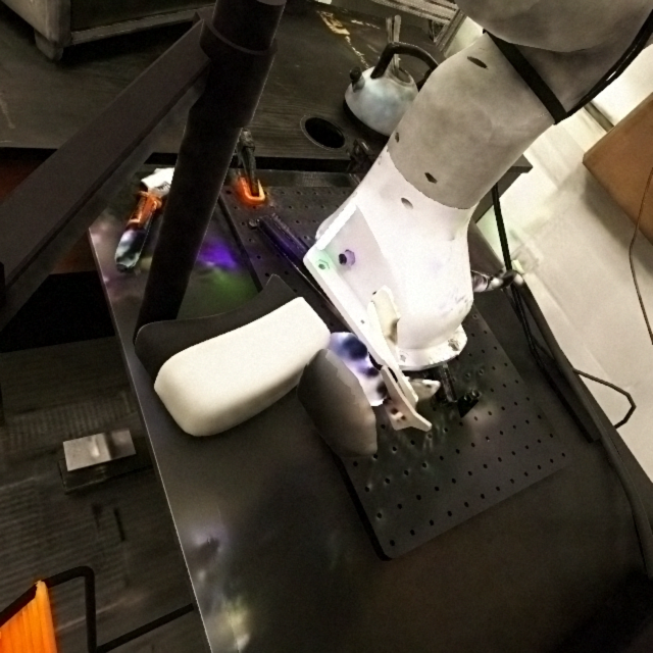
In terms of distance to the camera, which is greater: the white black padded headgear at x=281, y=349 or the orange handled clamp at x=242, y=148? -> orange handled clamp
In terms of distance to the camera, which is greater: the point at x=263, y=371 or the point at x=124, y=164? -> point at x=263, y=371
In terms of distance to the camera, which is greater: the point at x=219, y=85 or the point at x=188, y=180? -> point at x=188, y=180
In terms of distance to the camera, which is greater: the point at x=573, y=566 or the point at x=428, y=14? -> point at x=428, y=14
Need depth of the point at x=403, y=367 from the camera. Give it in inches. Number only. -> 21
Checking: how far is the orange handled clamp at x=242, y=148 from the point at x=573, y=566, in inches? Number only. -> 24
